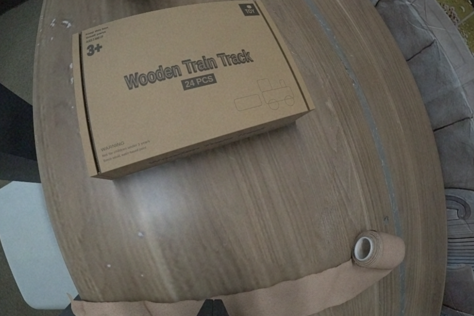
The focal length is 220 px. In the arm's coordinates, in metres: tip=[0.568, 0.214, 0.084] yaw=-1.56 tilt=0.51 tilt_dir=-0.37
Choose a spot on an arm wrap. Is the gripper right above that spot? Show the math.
Arm wrap: pixel (371, 245)
Where the gripper would land: (193, 247)
Error right in the picture ≈ 0.216 m
Error up in the picture ≈ -0.018 m
Picture right, in the arm's axes = (cos(yaw), sin(yaw)) = (cos(-1.56), sin(-1.56)) = (0.011, -1.000)
Picture up, in the arm's axes = (-sin(yaw), cos(yaw)) = (1.000, 0.011)
Move = error right · picture right + error up · picture up = 0.216 · (0.011, -1.000) + (-0.018) · (1.000, 0.011) = (-0.016, -0.216) m
Goal = tip + move = (0.568, 0.214) + (-0.016, -0.216) = (0.552, -0.002) m
Length of the move = √((-0.016)² + (-0.216)²) = 0.217 m
Lined up (within 0.02 m)? 0.217 ≥ 0.02, so no
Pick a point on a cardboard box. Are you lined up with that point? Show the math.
Cardboard box: pixel (123, 111)
Where the gripper would land: (193, 247)
Error right in the picture ≈ -0.063 m
Error up in the picture ≈ 0.123 m
Picture right, in the arm's axes = (cos(yaw), sin(yaw)) = (cos(-1.56), sin(-1.56)) = (0.011, -1.000)
Picture up, in the arm's axes = (-sin(yaw), cos(yaw)) = (1.000, 0.011)
Move = error right · picture right + error up · picture up = -0.063 · (0.011, -1.000) + 0.123 · (1.000, 0.011) = (0.122, 0.064) m
Goal = tip + move = (0.568, 0.214) + (0.122, 0.064) = (0.690, 0.278) m
Length of the move = √(0.122² + 0.064²) = 0.138 m
Lined up (within 0.02 m)? 0.138 ≥ 0.02, so no
